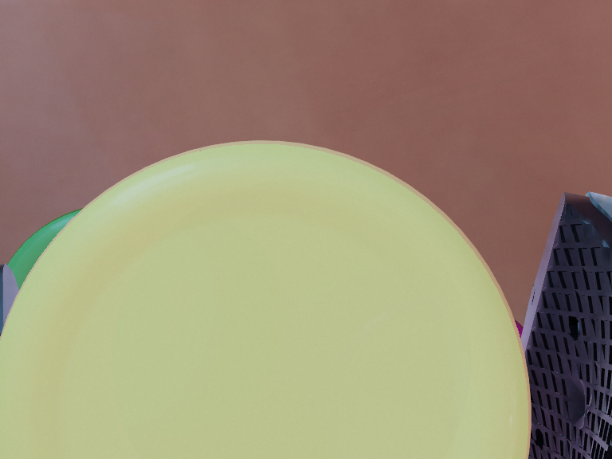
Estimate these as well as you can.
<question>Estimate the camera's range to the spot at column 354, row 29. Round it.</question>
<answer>Around 27 cm.</answer>
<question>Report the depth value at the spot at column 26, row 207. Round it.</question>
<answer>Around 26 cm.</answer>
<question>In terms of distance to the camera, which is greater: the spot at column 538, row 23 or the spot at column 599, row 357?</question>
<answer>The spot at column 538, row 23 is farther.</answer>
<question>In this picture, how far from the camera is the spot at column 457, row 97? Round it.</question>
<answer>Maybe 26 cm.</answer>
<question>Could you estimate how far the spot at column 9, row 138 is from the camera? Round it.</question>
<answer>Somewhere near 26 cm.</answer>
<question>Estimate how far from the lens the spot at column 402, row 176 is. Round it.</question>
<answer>I'd say 26 cm.</answer>
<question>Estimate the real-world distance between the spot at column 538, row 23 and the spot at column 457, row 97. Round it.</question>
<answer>Just about 4 cm.</answer>
